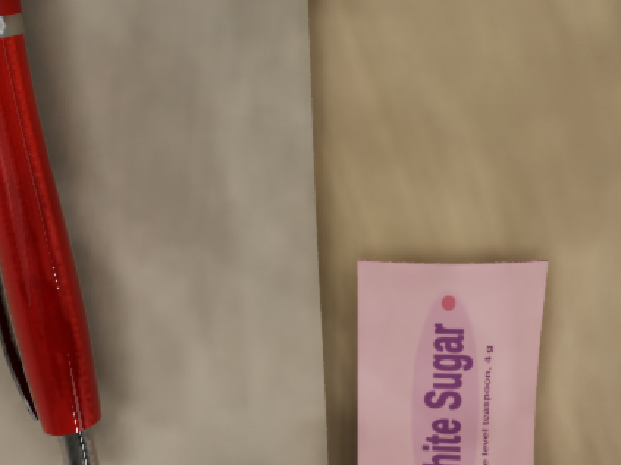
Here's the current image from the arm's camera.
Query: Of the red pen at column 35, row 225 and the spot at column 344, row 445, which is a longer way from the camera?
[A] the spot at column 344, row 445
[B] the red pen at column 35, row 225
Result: [A]
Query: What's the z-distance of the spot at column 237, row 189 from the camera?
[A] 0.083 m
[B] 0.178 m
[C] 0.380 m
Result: [B]
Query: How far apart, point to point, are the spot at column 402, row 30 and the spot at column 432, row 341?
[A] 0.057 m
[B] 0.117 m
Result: [A]
